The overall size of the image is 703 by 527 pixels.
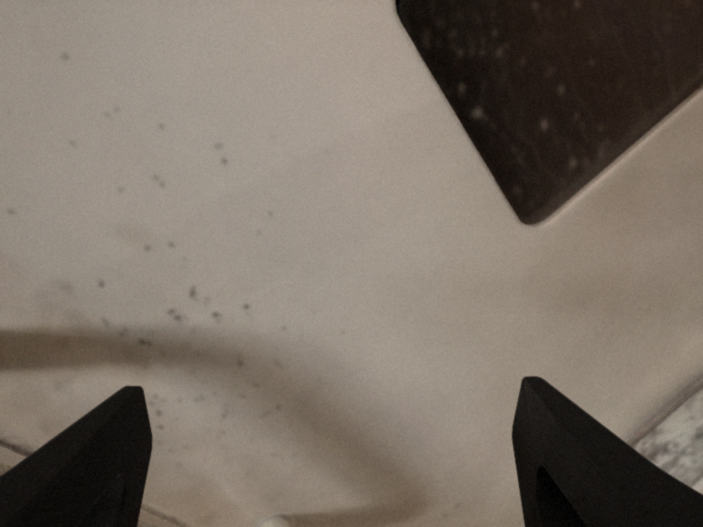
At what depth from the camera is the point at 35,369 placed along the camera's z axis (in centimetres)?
16.6

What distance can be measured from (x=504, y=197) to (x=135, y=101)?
109mm

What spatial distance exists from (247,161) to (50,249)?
0.162 feet

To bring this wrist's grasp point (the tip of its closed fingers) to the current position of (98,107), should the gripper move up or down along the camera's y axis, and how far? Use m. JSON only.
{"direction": "up", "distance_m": 0.058}

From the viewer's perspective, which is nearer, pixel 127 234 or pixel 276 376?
pixel 127 234

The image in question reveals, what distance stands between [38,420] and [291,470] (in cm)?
8.4

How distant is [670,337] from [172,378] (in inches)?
8.10

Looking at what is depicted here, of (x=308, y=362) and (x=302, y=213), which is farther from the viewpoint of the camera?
(x=308, y=362)

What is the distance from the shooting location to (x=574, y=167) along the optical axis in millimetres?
209

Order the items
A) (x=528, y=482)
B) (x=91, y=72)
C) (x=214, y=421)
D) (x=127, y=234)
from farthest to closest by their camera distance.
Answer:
(x=214, y=421) > (x=127, y=234) > (x=91, y=72) > (x=528, y=482)

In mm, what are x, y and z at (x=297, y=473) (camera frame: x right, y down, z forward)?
(-19, 72, 226)

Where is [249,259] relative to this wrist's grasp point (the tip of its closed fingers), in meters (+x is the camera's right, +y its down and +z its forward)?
(-0.023, -0.026, 0.058)

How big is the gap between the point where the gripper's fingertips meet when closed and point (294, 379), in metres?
0.089

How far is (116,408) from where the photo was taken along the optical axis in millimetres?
101

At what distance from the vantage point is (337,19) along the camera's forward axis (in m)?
0.150

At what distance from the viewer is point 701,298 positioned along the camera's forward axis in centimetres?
27.2

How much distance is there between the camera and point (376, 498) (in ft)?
0.823

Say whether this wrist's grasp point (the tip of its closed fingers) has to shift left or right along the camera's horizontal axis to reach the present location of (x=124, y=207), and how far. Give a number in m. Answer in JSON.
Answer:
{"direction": "left", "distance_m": 0.049}

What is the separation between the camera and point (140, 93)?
14.1 centimetres

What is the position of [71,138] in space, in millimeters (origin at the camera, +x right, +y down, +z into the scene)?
(-60, -27, 141)

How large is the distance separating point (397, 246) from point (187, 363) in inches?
2.67

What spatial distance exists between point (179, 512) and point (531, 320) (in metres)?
0.135

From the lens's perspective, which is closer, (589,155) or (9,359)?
(9,359)

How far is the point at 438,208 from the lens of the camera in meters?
0.190

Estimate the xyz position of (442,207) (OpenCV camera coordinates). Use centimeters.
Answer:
(2.6, -1.6, 19.1)

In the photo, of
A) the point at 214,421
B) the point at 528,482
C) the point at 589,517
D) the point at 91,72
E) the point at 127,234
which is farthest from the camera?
the point at 214,421

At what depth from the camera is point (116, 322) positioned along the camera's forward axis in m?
0.168
